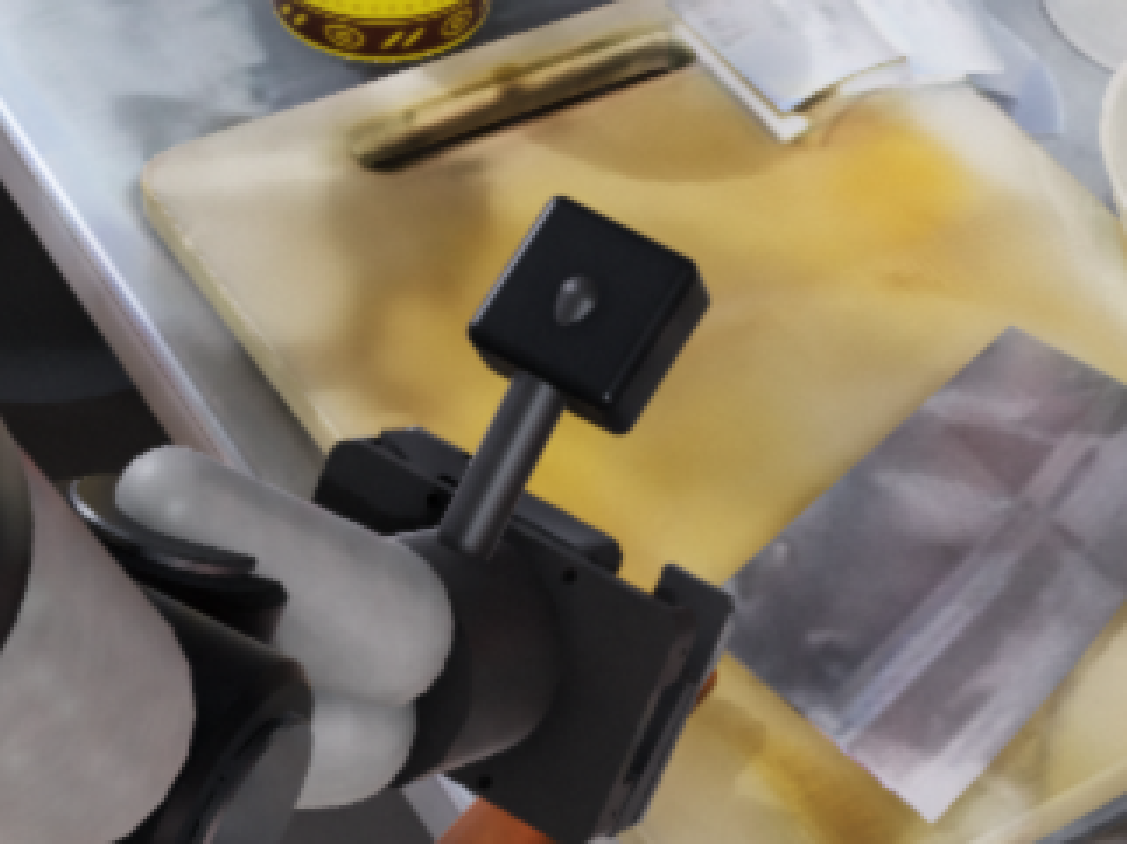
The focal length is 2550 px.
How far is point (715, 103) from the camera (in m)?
0.943
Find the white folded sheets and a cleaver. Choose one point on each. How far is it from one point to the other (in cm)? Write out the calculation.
White folded sheets: at (764, 29), depth ≈ 96.6 cm
Cleaver: at (908, 684), depth ≈ 76.4 cm
Offset in the image plane ≈ 24.9 cm
Depth offset = 96.6 - 76.4 = 20.2 cm
Straight-line distance = sqrt(offset in the image plane^2 + depth offset^2) = sqrt(24.9^2 + 20.2^2) = 32.1 cm
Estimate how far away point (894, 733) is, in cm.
75.2
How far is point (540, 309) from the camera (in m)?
0.586
